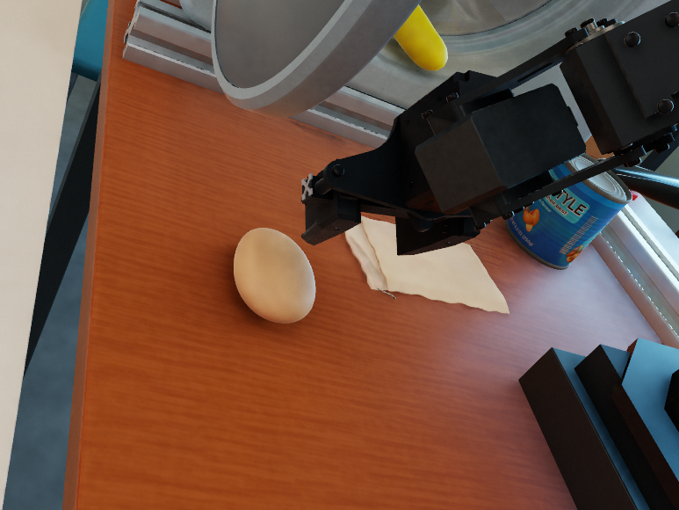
- point <642, 280> camera distance: 63.1 cm
- distance from camera to point <379, 447>: 34.3 cm
- point <299, 147> distance to camera: 52.8 cm
- point <38, 61> compared to point <399, 42>, nearer: point <38, 61>
- distance from camera to point <74, 422>: 28.7 cm
- point <642, 280>–point <299, 147> distance: 33.2 cm
